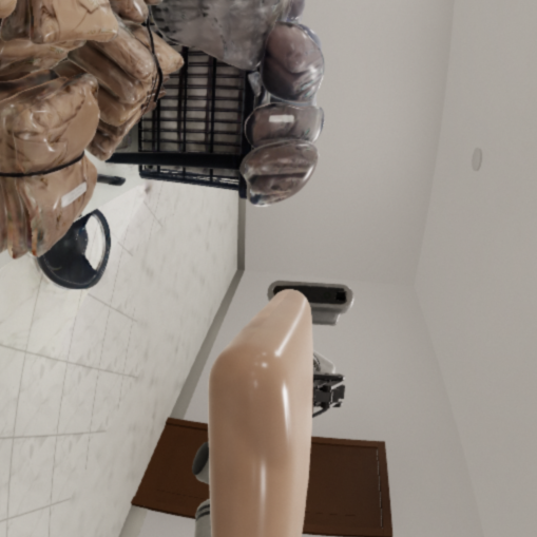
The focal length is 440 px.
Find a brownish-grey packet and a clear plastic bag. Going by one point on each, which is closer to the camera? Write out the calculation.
Brownish-grey packet: pixel (281, 166), depth ≈ 70.8 cm
Clear plastic bag: pixel (216, 17), depth ≈ 62.0 cm
Comparison: 62.0 < 70.8
Answer: clear plastic bag
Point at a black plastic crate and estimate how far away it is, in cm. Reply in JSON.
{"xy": [212, 159], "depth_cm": 73.6}
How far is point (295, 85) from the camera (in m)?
0.702
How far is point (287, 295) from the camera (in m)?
0.259
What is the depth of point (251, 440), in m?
0.136
